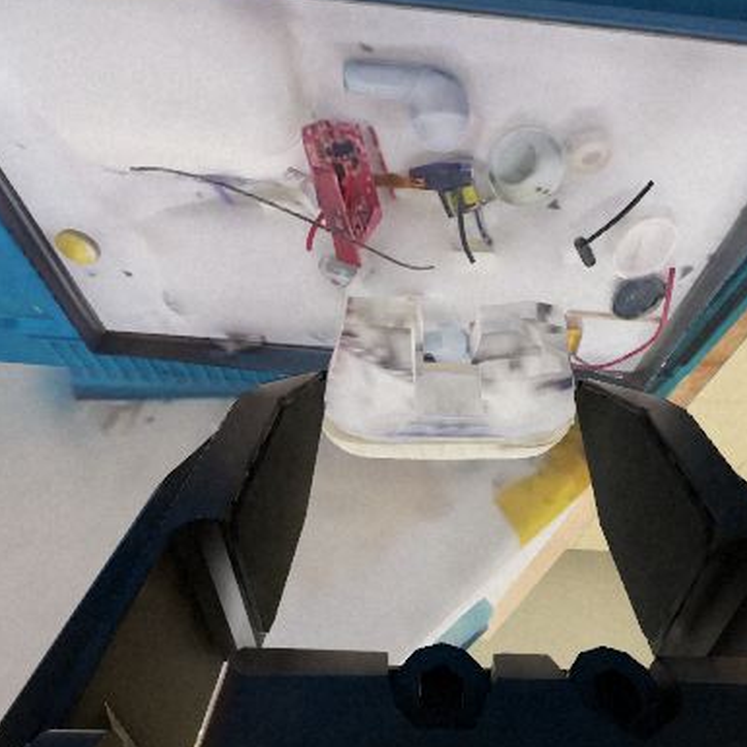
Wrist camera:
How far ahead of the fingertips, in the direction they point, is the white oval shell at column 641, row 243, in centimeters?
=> 3.5 cm
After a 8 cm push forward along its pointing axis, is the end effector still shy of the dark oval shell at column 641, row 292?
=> No
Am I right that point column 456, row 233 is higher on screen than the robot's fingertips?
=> Yes
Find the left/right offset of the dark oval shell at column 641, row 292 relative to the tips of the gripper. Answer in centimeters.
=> 5.7 cm to the right
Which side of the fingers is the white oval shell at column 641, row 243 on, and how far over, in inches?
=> 2.0 in to the right
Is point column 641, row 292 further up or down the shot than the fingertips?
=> Up
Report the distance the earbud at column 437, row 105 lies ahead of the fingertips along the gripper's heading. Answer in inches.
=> 0.7 in
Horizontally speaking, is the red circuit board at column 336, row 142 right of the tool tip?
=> No
